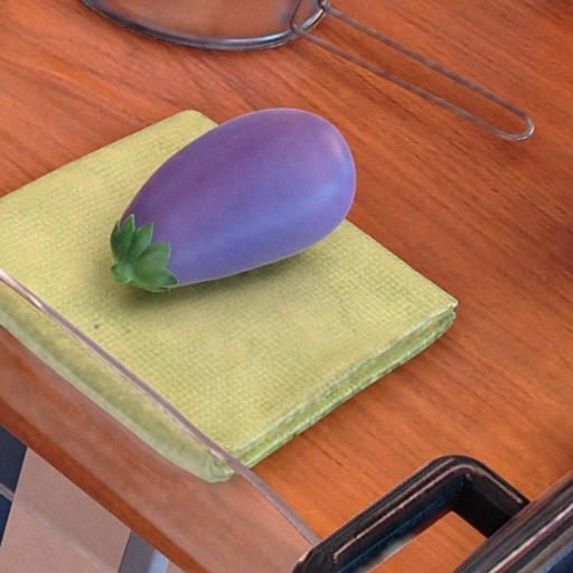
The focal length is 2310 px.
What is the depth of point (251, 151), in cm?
60.1
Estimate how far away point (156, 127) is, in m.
0.658
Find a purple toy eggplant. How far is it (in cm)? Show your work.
Position in the image: (157, 244)
Edge pixels: (109, 238), (352, 157)
Size in the image = sqrt((352 - 109)^2 + (238 - 157)^2) = 256 px
Physical size ≈ 7.0 cm
Depth = focal length * physical size / size in the image = 2310 * 7.0 / 256 = 63.2 cm
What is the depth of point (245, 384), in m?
0.588
